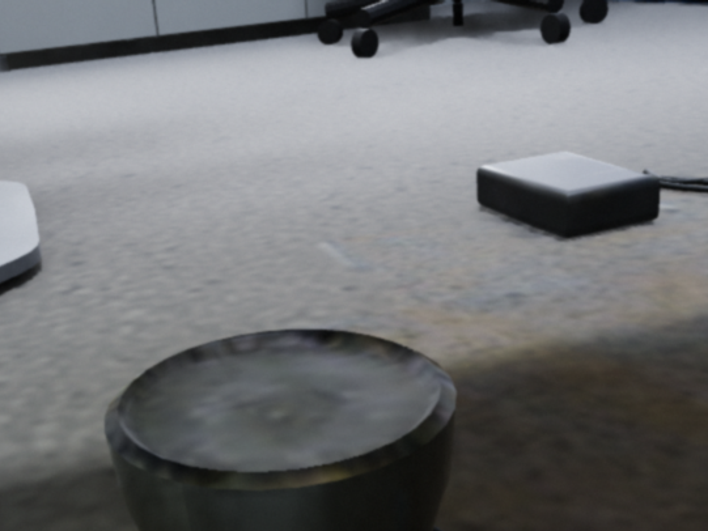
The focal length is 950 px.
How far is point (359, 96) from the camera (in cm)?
143.5
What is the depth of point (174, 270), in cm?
70.7
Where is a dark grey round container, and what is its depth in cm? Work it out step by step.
Location: (253, 445)
Opposite edges: (116, 478), (448, 478)
Size in pixels = 448 - 116 = 332 px
Real size ≈ 10.6 cm
Depth = focal length * real size / size in pixels = 950 * 10.6 / 332 = 30.3 cm
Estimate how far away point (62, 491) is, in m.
0.42
